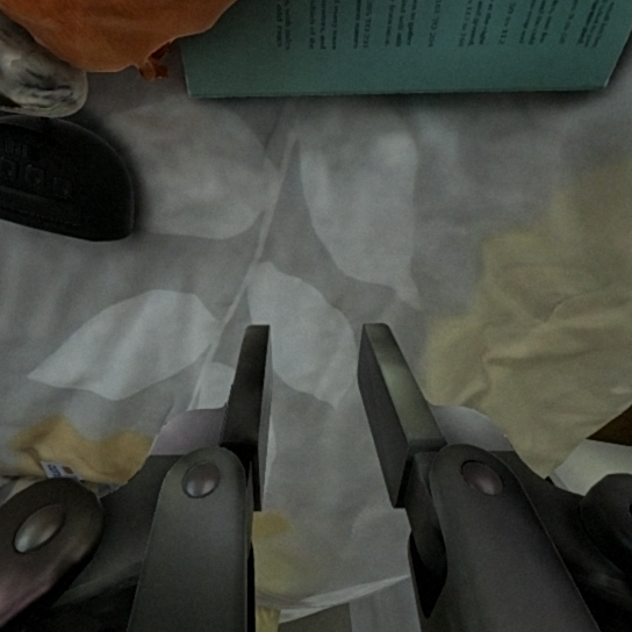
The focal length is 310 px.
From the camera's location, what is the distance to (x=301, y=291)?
0.240m

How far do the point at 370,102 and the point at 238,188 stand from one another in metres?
0.097

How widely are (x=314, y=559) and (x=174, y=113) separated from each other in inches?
20.96

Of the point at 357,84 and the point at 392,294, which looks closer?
the point at 357,84

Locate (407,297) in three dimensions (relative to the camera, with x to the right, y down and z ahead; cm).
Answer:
(7.0, -1.9, 24.9)

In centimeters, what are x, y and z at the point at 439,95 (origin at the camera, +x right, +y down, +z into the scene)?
(7.4, -13.7, 17.9)

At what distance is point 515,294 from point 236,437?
27.2 centimetres

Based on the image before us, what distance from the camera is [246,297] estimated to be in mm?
246

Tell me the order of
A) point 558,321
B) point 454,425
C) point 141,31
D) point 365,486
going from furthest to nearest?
point 365,486
point 558,321
point 141,31
point 454,425

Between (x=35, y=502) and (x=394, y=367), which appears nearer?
(x=35, y=502)

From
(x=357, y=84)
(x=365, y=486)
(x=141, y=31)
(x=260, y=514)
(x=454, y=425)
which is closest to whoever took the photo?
(x=454, y=425)

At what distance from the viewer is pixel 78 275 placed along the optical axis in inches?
9.12

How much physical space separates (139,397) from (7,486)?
0.217m

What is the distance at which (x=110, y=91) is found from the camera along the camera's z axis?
165mm

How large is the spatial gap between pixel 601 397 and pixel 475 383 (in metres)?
0.121

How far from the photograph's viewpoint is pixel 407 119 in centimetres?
18.0

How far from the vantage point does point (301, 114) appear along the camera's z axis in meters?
0.176

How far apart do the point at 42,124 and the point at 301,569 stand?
22.06 inches

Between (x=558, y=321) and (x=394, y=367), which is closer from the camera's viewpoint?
(x=394, y=367)

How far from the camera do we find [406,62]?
0.495ft

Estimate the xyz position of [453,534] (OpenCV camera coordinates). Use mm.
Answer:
(17, 26, 43)

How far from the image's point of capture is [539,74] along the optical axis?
166 mm

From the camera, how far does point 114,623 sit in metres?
0.043
